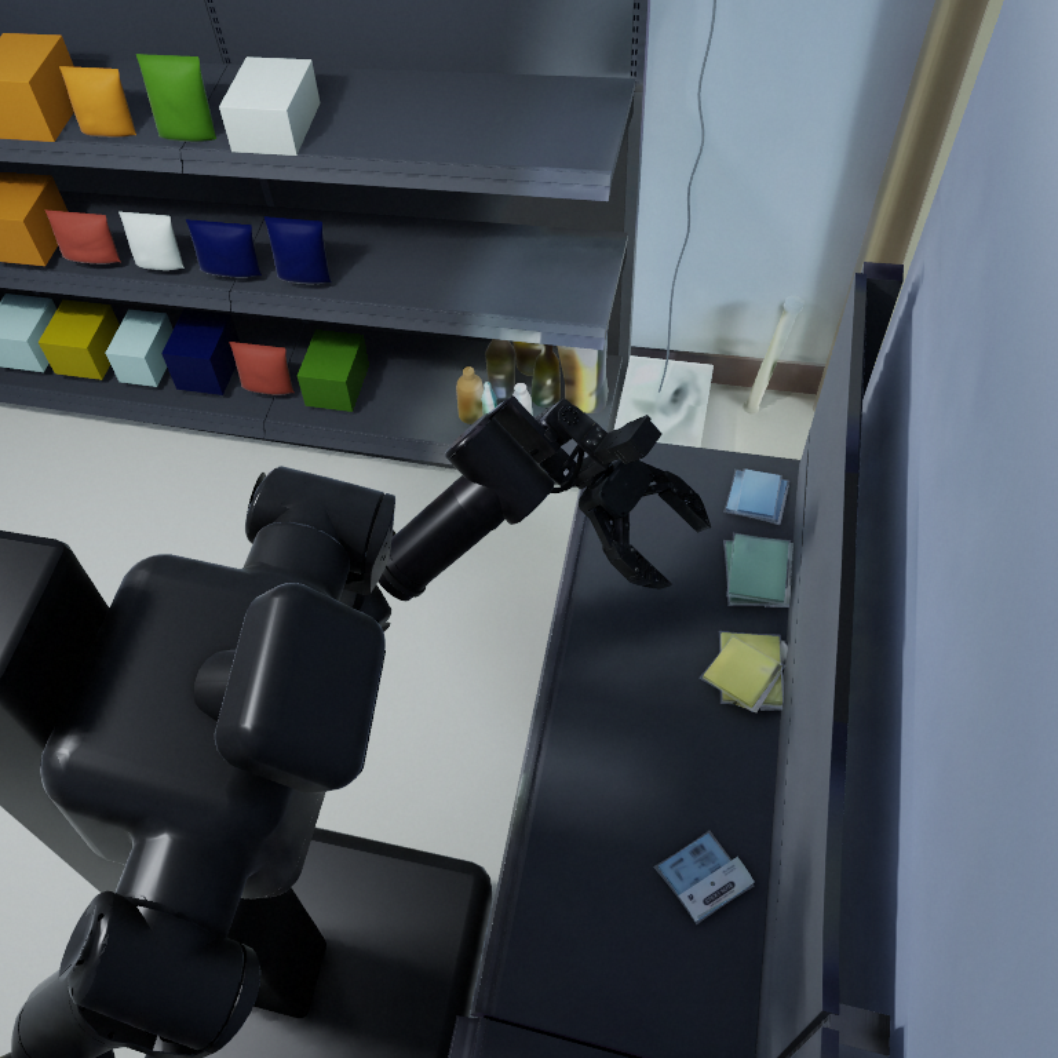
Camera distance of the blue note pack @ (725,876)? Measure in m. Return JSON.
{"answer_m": 1.3}

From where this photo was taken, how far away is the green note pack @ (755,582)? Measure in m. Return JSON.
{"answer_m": 1.5}

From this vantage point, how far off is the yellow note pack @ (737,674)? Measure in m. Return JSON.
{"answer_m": 1.5}

